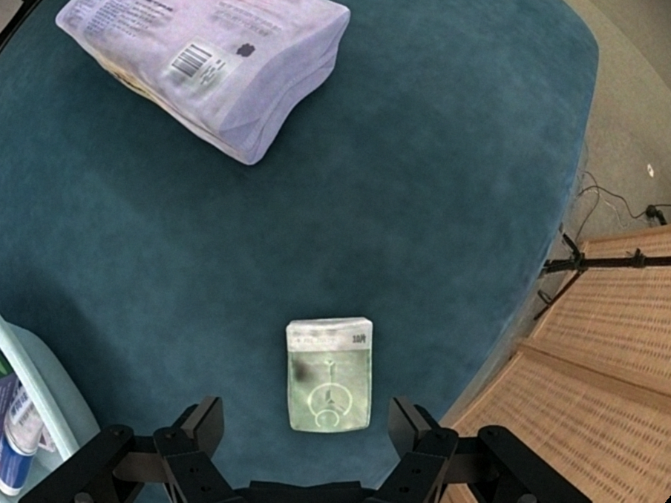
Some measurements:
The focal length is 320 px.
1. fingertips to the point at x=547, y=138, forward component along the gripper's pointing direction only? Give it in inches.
About 2.4 inches
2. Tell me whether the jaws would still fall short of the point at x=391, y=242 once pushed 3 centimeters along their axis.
Yes
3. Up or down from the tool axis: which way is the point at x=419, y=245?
Up
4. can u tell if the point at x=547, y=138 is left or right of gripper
Right
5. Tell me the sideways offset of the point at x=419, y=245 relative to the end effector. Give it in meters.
0.078 meters right
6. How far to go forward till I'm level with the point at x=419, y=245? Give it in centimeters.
About 6.7 centimeters
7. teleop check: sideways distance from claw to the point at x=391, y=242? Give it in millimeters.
58 millimeters right
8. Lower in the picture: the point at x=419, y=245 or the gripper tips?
The gripper tips
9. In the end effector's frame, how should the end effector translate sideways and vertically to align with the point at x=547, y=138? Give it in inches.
8.3 inches right / 6.9 inches up
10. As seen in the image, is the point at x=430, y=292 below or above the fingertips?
Above
